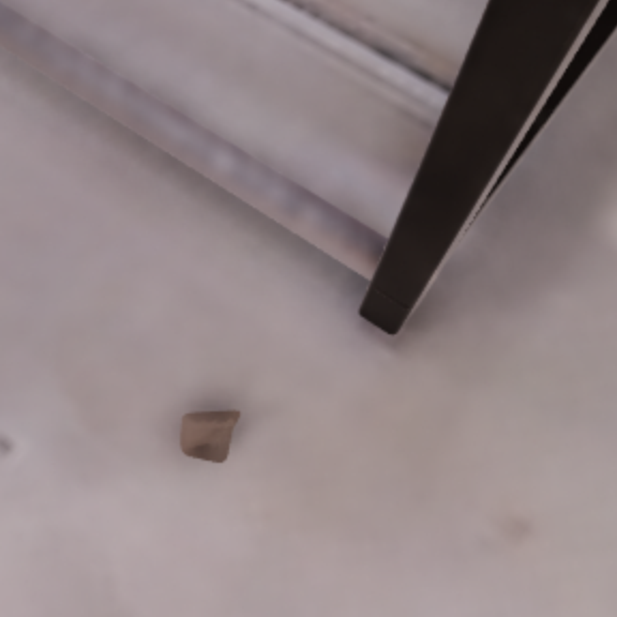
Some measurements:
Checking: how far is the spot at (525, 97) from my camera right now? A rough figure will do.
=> about 11 centimeters
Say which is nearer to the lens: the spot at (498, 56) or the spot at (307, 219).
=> the spot at (498, 56)
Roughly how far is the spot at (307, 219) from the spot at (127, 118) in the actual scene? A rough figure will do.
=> about 6 centimeters
